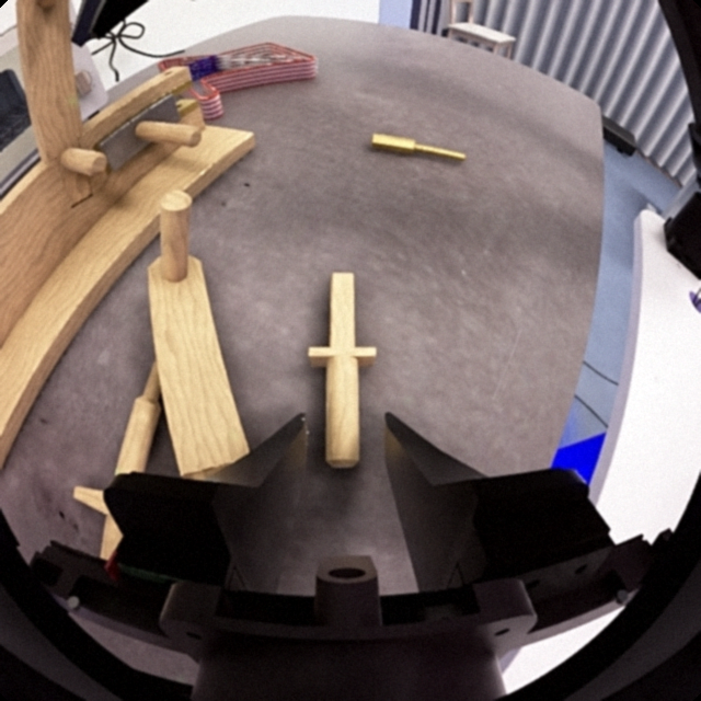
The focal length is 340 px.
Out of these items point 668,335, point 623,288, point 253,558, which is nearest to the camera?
point 253,558

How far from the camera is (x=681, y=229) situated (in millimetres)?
196

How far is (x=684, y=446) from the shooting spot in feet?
0.470

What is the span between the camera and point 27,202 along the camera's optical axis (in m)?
0.126

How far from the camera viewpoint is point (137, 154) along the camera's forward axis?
0.188 meters

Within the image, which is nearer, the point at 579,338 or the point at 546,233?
the point at 579,338

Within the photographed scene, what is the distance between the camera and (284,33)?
16.96 inches

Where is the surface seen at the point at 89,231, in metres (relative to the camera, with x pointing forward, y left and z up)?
(0.183, 0.190, 0.086)

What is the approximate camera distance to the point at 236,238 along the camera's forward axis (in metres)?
0.197

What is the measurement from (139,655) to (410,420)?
0.626 ft

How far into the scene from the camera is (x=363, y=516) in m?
0.135

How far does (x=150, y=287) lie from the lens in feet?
0.486

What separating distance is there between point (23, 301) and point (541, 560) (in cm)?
28.9

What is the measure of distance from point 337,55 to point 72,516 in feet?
1.898

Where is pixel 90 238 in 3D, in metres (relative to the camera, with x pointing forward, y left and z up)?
(0.181, 0.185, 0.080)

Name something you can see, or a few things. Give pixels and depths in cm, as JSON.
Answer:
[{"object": "pin", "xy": [389, 145], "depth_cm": 23.0}, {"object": "grey metal bracket", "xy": [165, 130], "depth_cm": 16.1}, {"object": "starting peg", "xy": [338, 406], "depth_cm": 14.0}, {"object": "warp", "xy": [210, 91], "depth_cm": 26.0}]

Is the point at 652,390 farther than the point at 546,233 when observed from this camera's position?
No

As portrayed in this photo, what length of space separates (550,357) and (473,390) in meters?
0.054
